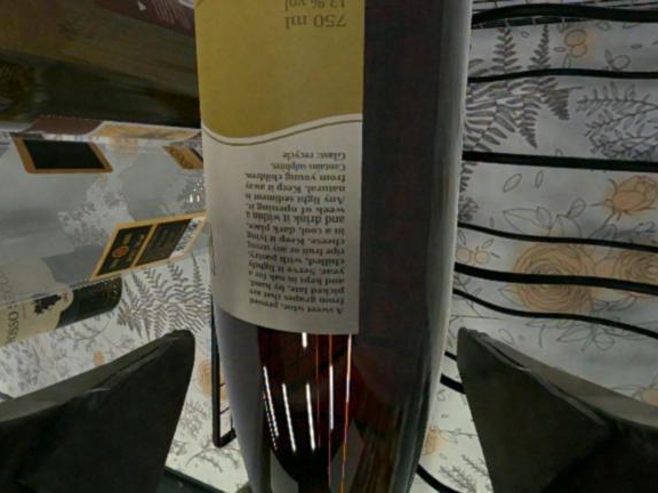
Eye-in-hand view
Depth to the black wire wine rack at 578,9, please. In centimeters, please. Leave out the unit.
12.1

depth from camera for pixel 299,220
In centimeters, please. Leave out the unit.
9.9

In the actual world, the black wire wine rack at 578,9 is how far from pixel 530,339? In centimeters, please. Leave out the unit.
18.6

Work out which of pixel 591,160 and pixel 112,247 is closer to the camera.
pixel 591,160

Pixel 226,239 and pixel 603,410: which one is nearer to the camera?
pixel 603,410

